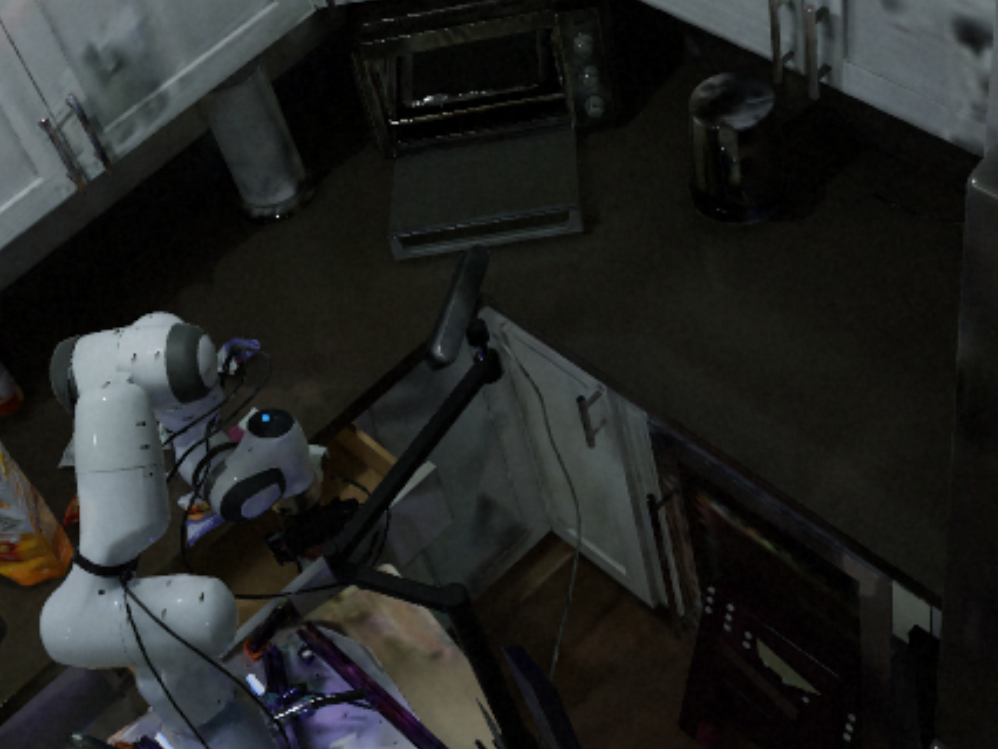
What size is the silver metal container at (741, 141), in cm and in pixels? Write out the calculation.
Real size ≈ 22.2 cm
Opposite edges: (736, 72), (736, 210)
Apparent size = 210 − 72 = 138 px
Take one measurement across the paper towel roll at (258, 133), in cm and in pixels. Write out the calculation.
Real size ≈ 12.5 cm
Opposite edges: (220, 149), (285, 123)
Apparent size = √((285 − 220)² + (149 − 123)²) = 70 px
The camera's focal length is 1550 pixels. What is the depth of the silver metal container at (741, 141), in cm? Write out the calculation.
Distance = focal length × real size ÷ apparent size = 1550 × 22.2 ÷ 138 = 249.3 cm
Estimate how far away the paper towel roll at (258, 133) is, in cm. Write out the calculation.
Distance = focal length × real size ÷ apparent size = 1550 × 12.5 ÷ 70 = 276.8 cm
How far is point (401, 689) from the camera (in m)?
2.23
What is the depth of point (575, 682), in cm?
317.4
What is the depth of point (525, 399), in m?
2.90
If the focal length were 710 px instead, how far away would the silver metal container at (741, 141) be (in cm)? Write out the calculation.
Distance = focal length × real size ÷ apparent size = 710 × 22.2 ÷ 138 = 114.2 cm
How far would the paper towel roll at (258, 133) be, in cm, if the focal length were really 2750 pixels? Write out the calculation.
Distance = focal length × real size ÷ apparent size = 2750 × 12.5 ÷ 70 = 491.1 cm
